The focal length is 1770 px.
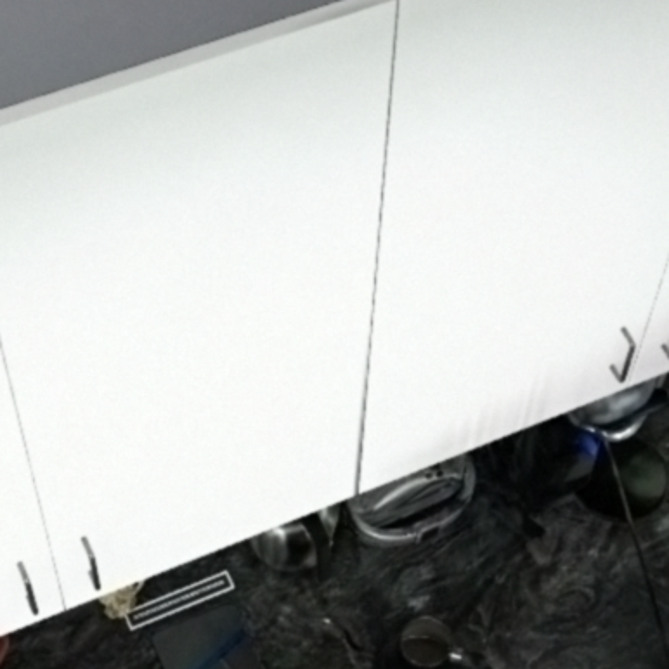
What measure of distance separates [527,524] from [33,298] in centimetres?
136.4

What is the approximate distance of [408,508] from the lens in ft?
9.529

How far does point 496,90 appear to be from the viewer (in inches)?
71.78

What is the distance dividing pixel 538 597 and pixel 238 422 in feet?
3.001

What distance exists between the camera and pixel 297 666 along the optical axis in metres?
2.796

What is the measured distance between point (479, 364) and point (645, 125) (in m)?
0.434

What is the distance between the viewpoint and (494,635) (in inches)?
111.57

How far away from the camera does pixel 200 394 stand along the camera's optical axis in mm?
2050

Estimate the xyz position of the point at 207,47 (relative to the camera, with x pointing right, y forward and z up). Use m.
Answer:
(-0.114, 1.597, 0.257)

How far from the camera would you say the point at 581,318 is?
2319mm

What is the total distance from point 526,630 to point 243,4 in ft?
4.893

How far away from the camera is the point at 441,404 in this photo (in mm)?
2343

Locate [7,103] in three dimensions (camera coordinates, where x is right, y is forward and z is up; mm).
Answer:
(-286, 1557, 202)

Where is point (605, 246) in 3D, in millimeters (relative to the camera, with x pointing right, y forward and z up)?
(335, 2193, 108)

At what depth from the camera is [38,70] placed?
5.178 feet

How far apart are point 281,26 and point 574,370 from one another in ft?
3.161

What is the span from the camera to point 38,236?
5.530 feet

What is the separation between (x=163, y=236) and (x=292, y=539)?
3.625ft
